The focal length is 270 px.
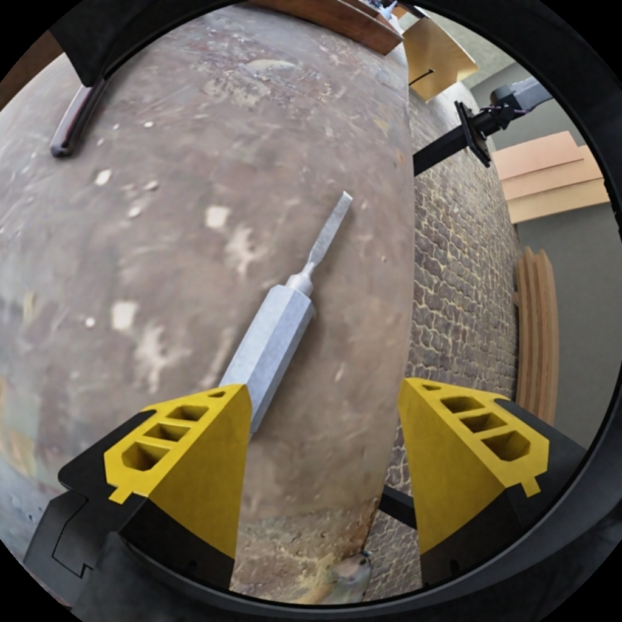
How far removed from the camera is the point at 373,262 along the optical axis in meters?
0.229

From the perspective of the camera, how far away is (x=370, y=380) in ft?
0.691

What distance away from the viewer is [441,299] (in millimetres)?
1514

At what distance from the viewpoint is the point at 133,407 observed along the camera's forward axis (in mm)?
126

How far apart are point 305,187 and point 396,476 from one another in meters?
1.451

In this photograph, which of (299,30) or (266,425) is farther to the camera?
(299,30)

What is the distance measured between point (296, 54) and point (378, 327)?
354mm

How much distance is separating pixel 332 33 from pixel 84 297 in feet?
1.777

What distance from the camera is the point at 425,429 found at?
68mm

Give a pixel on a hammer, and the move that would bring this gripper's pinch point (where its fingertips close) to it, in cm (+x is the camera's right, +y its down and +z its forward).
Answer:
(68, 133), offset (-17.8, -15.8, 0.6)

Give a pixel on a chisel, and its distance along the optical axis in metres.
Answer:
(291, 305), 0.152 metres

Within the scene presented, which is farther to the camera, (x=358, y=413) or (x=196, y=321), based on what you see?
(x=358, y=413)

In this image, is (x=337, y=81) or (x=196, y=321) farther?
(x=337, y=81)

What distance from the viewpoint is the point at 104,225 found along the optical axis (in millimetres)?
128

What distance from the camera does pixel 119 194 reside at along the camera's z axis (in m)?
0.134

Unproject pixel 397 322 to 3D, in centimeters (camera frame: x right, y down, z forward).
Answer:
(7.9, 1.0, 23.4)

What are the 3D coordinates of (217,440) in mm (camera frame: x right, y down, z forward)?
(-26, 36, 64)

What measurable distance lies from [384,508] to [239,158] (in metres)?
0.620

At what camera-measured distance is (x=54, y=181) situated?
0.351 feet
